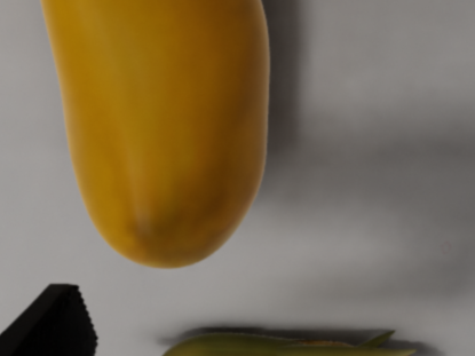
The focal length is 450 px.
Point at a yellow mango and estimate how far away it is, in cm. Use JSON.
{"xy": [173, 156], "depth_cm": 11.0}
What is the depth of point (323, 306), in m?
0.276
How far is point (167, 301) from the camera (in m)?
0.271
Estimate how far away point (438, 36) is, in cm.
14.7
